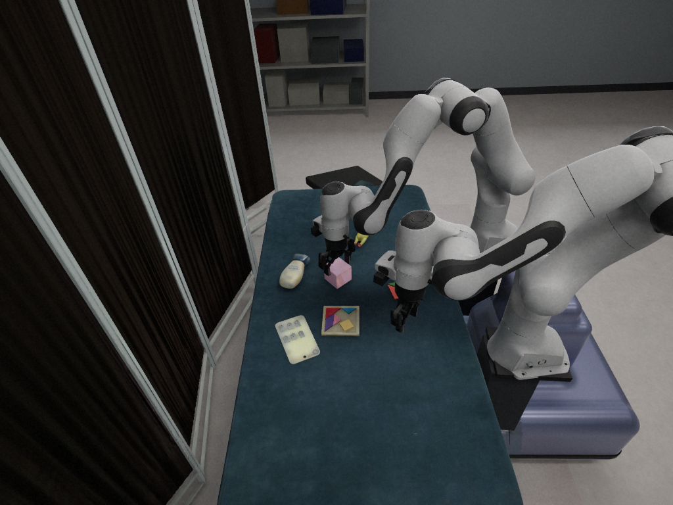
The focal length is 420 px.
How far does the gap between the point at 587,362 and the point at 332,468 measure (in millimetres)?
1153

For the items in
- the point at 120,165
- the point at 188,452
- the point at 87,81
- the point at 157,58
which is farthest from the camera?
the point at 188,452

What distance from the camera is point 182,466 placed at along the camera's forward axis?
4.981ft

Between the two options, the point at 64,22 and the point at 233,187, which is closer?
the point at 64,22

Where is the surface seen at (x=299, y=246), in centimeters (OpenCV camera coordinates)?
(-14.8, -2.2, 165.5)

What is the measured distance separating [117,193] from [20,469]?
28.99 inches

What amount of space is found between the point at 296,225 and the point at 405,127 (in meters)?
0.75

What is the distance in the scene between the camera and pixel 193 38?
1557 mm

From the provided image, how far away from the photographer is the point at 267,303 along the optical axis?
143.4 centimetres

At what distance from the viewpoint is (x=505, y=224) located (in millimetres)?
1505

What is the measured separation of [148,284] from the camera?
4.547 ft

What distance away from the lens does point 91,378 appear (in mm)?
1051

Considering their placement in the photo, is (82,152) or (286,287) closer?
(82,152)

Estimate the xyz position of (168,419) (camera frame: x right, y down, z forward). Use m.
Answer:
(-0.560, 0.558, 1.385)

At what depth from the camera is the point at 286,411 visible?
1.13m

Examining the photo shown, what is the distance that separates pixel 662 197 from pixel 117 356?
126.3cm

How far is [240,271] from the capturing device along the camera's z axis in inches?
87.70
